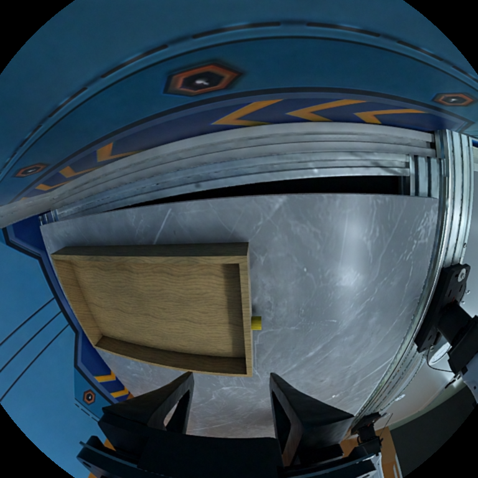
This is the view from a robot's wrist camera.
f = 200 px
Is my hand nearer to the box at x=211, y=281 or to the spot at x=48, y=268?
box
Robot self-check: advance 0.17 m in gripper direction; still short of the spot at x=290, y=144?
nope
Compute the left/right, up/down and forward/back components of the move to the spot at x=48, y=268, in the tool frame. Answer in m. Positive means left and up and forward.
+0.408, +0.032, +0.172
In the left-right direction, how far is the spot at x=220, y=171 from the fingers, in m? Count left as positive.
+0.016
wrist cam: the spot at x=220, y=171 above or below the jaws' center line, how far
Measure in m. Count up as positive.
+0.177
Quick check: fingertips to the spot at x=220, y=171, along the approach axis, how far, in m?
0.109
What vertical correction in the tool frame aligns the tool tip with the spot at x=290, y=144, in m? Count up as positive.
+0.213
